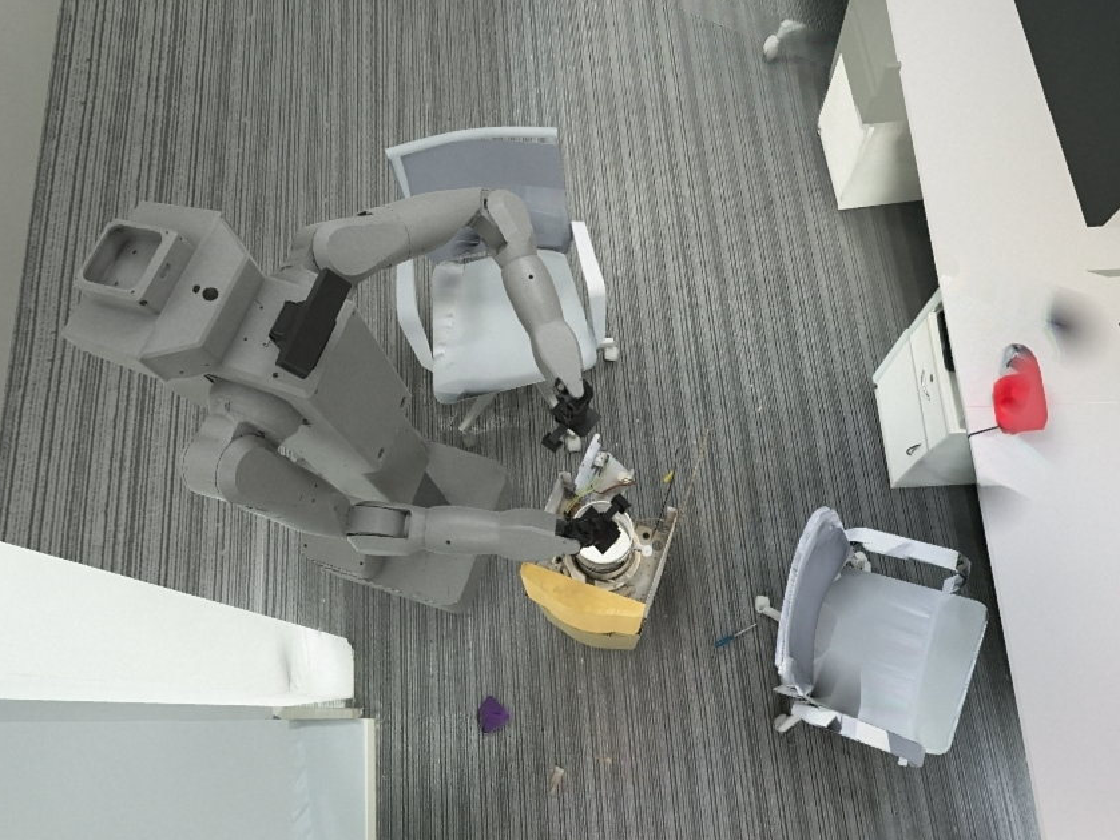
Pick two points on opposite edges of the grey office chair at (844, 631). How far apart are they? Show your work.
Actual span: about 71.2 cm
Edge pixels: (755, 605), (972, 669)
Span in the image = sqrt((972 - 755)^2 + (669 - 605)^2) = 226 px
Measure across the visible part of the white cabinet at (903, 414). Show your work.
Actual span: about 44.0 cm
Edge pixels: (892, 347), (913, 468)
Span in the image = sqrt((913 - 892)^2 + (468 - 347)^2) = 123 px
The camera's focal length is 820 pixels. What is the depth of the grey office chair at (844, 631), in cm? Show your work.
Distance = focal length * actual span / span in the image = 820 * 71.2 / 226 = 258.3 cm
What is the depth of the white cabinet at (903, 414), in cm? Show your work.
Distance = focal length * actual span / span in the image = 820 * 44.0 / 123 = 293.3 cm
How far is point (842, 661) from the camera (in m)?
2.36
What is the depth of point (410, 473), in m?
2.09
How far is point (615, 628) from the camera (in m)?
2.12
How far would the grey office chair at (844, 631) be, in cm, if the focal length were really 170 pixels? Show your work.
Distance = focal length * actual span / span in the image = 170 * 71.2 / 226 = 53.6 cm
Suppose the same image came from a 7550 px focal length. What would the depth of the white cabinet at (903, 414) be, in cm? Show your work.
Distance = focal length * actual span / span in the image = 7550 * 44.0 / 123 = 2700.8 cm
